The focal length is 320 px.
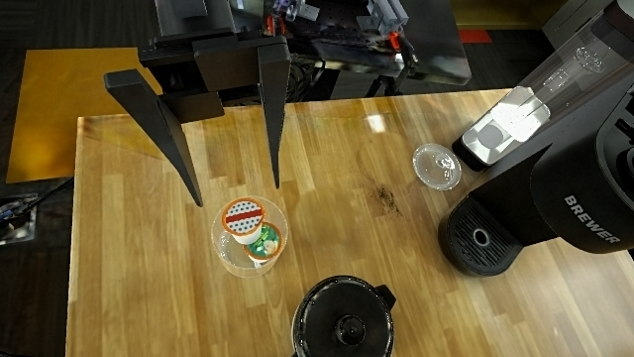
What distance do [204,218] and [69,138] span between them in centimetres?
110.5

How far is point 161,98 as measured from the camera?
24.4 centimetres

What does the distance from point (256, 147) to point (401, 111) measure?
0.974 ft

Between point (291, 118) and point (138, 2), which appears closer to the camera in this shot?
point (291, 118)

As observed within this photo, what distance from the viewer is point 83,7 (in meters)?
1.486

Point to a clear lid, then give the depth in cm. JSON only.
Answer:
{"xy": [444, 171], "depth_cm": 56.9}

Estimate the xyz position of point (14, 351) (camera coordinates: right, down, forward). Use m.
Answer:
(-0.882, 0.504, 0.930)

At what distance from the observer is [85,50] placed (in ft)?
4.571

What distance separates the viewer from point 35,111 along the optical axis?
1235 millimetres

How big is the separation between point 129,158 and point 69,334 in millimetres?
239

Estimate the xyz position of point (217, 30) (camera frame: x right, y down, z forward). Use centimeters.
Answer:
(-6.4, -9.6, 20.6)

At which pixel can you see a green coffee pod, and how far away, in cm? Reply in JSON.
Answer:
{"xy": [267, 241], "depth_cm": 41.0}

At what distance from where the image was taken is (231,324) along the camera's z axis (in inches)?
16.43

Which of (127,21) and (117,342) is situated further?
(127,21)

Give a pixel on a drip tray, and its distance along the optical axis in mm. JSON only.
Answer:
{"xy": [489, 249], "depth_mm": 506}

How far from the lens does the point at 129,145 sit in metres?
0.490

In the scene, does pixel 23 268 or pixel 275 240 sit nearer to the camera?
pixel 275 240

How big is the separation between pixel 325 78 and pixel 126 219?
0.590m

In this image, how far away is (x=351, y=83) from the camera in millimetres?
1622

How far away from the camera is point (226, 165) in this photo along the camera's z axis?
508mm
